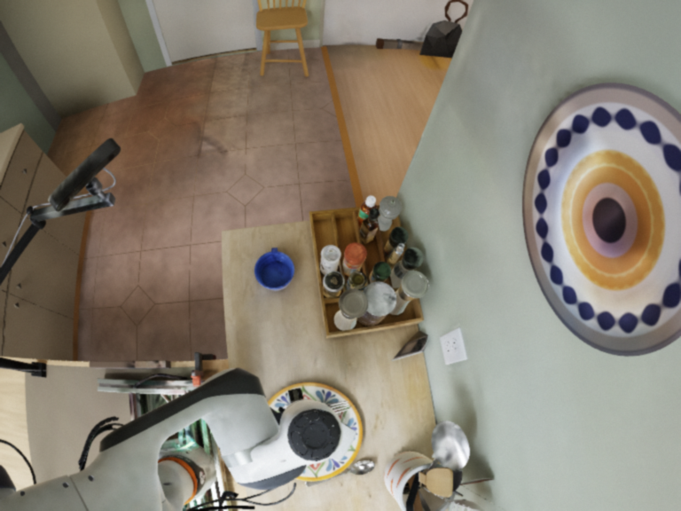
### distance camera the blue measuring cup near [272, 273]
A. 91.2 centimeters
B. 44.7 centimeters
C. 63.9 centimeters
A

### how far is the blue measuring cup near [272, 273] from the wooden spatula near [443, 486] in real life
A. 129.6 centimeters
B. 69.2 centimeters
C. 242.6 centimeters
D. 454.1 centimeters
B

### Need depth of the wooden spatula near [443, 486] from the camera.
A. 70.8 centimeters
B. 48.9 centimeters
B

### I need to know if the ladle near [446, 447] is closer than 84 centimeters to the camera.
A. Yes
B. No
A

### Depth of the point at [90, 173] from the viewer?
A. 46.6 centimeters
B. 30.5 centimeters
A

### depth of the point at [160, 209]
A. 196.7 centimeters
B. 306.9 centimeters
A

